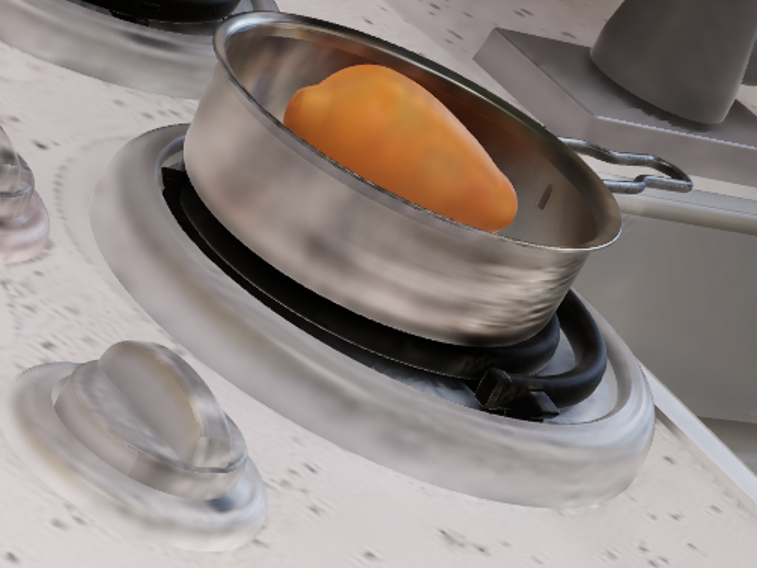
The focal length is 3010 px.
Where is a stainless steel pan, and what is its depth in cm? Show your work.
Location: (384, 270)
Edge pixels: (198, 102), (582, 267)
Size in pixels = sqrt((582 - 198)^2 + (267 - 102)^2) = 418 px
Physical size: about 8.7 cm
Distance = focal length * physical size / size in pixels = 3010 * 8.7 / 418 = 62.6 cm
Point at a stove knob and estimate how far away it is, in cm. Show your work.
Location: (200, 449)
Edge pixels: (91, 360), (226, 495)
Size in pixels = sqrt((226 - 91)^2 + (495 - 360)^2) = 191 px
Physical size: about 3.7 cm
Distance = focal length * physical size / size in pixels = 3010 * 3.7 / 191 = 58.3 cm
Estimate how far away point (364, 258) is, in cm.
61.2
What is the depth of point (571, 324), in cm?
67.6
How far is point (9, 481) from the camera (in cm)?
53.8
